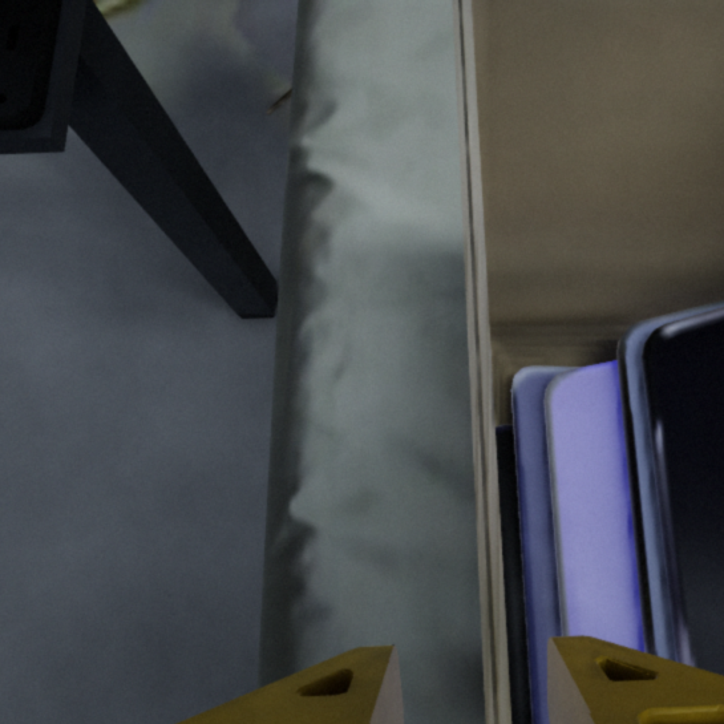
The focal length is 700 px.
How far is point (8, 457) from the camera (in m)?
0.78
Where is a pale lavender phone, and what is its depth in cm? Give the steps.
Location: (611, 561)
Endpoints: (552, 513), (630, 505)
Span in the image = √((630 − 552)² + (513 − 505)²) = 78 px
Physical span ≈ 2.8 cm
Depth = focal length × physical span / span in the image = 700 × 2.8 / 78 = 25.1 cm
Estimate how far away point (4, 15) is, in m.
0.34
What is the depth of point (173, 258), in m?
0.83
